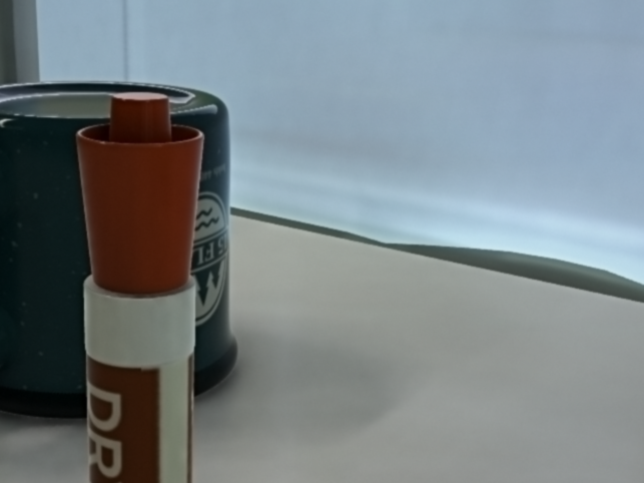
depth of the spot at [447, 364]
Answer:
about 37.4 centimeters
What's the distance from my viewpoint to the spot at [372, 423]?
Answer:
about 32.4 centimeters
What depth would a depth sensor at the camera report for the spot at [123, 429]?
Answer:
about 15.7 centimeters
Which is more close to camera, the spot at [534, 422] or the spot at [190, 443]?
Answer:
the spot at [190, 443]
Which is nearer to us in this shot, the spot at [342, 408] or the spot at [373, 320]?
Answer:
the spot at [342, 408]
Say how far the spot at [123, 429] is from the spot at [373, 320].
Answer:
about 26.4 centimeters
